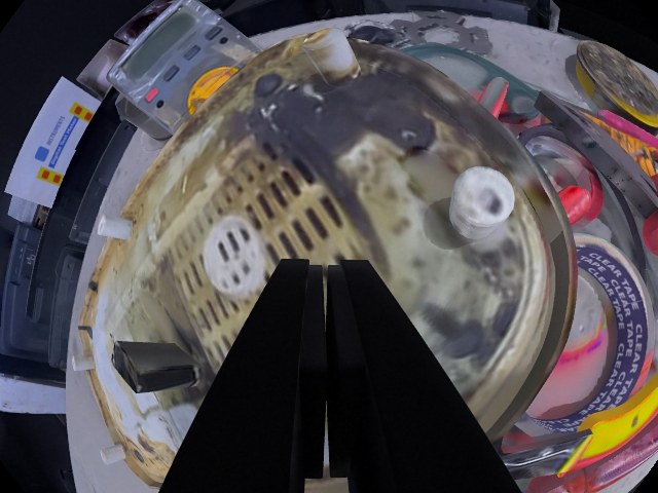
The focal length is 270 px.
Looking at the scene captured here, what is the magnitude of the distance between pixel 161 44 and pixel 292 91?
0.137m

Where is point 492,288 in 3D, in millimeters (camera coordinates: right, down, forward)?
(47, 12, 67)

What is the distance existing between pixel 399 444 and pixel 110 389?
27.4cm

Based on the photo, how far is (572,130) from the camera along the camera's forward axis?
91mm

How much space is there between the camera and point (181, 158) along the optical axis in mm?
133

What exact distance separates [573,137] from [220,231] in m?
0.182

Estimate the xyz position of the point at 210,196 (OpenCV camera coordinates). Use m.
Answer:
(-0.053, -0.022, 0.111)

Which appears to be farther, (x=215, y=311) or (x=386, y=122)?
(x=215, y=311)

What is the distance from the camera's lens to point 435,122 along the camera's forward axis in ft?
0.260

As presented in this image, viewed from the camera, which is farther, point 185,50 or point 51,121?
point 51,121

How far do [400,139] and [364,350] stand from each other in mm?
73

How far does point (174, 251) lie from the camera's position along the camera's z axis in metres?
0.119

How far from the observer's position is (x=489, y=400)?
6.5 cm

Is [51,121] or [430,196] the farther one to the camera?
[51,121]

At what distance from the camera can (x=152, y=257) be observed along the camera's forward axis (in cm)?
13.0

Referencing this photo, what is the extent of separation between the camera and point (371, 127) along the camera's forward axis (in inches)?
3.34

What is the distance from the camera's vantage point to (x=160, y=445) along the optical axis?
0.431ft
